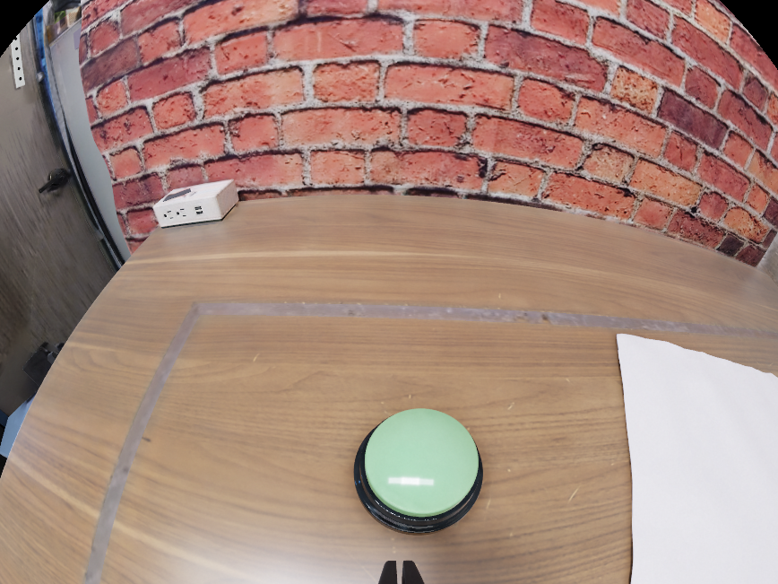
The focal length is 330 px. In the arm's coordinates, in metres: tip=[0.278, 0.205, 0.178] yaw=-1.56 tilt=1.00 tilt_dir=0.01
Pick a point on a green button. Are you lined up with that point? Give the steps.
Green button: pixel (419, 477)
Where the gripper would land, going straight down: (393, 570)
Error right in the picture ≈ 0.015 m
Error up in the picture ≈ 0.053 m
Picture right, in the arm's axes = (cos(yaw), sin(yaw)) = (cos(-1.56), sin(-1.56)) = (0.011, -1.000)
Picture up, in the arm's axes = (-sin(yaw), cos(yaw)) = (1.000, 0.011)
Move = error right × picture right + error up × picture up = 0.015 × (0.011, -1.000) + 0.053 × (1.000, 0.011) = (0.053, -0.014) m
Target = tip + move = (0.278, 0.205) + (0.053, -0.014) = (0.331, 0.191) m
Distance to move = √(0.053² + (-0.014)²) = 0.055 m
Lined up (within 0.02 m)? 0.055 ≥ 0.02, so no
